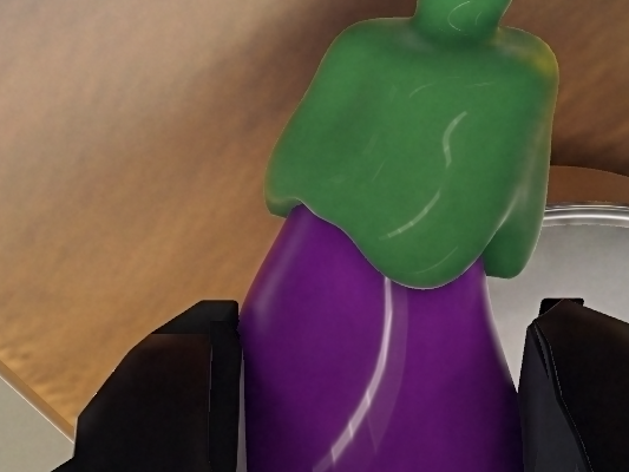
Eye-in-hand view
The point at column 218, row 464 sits 8 cm from the camera.
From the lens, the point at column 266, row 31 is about 14 cm away.
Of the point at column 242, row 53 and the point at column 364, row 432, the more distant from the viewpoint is the point at column 242, row 53.
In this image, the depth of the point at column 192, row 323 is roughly 10 cm.
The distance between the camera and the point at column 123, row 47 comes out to 15 cm.
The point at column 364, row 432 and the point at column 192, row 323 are 2 cm apart.
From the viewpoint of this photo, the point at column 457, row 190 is 8 cm away.
